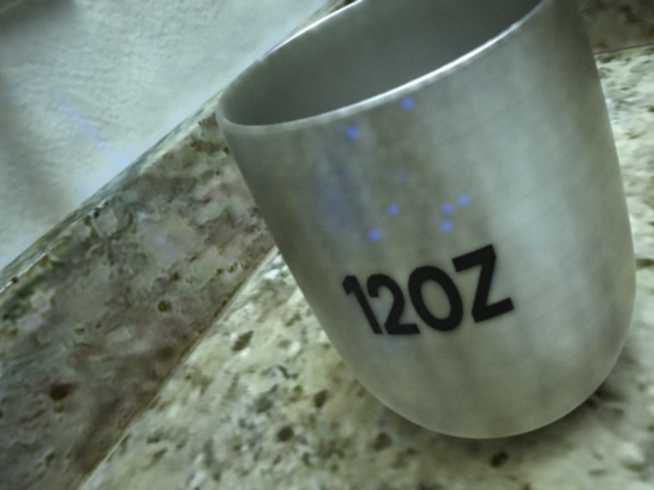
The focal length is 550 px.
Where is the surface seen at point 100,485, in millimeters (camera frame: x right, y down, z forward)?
(-85, 90, 207)

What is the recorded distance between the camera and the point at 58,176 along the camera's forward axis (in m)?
0.218

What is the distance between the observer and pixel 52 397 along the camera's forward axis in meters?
0.200

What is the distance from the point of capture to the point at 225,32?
281mm

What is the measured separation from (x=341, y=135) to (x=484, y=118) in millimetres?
24

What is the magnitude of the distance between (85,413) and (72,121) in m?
0.115

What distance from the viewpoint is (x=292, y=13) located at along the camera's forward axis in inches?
12.59

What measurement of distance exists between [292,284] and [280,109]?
0.120 metres

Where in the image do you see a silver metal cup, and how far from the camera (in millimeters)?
(482, 292), 106 millimeters

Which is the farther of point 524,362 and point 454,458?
point 454,458

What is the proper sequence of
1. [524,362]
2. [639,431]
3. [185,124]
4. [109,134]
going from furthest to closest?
1. [185,124]
2. [109,134]
3. [639,431]
4. [524,362]

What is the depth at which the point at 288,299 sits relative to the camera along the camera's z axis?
249 mm

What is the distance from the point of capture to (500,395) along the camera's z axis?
124 millimetres

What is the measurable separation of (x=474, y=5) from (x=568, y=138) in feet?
0.199

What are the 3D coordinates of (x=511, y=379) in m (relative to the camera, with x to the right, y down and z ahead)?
(0.041, 0.030, 0.120)

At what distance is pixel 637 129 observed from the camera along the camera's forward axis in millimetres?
238

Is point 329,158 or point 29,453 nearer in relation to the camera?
point 329,158

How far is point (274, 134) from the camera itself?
0.321ft
